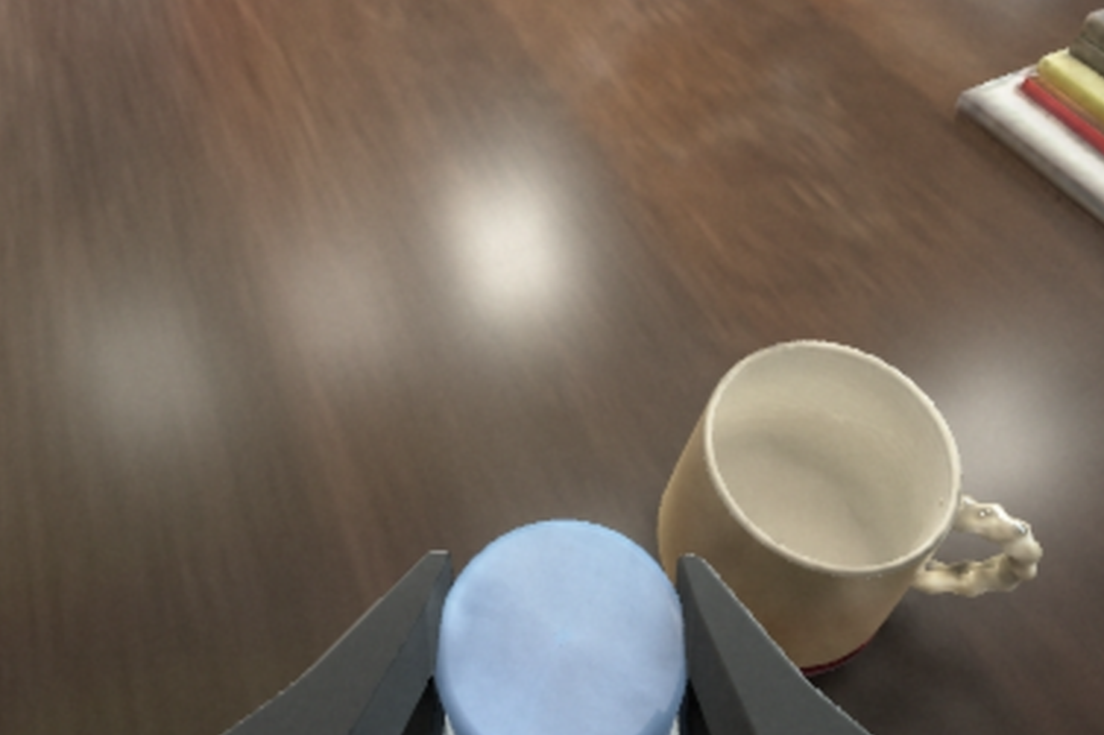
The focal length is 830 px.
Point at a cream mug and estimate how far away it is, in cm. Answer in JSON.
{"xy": [841, 540], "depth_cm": 32.8}
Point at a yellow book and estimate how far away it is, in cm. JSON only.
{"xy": [1102, 101], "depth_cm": 46.9}
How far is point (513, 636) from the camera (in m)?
0.098
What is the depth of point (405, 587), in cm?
9.4
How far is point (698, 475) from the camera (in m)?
0.267
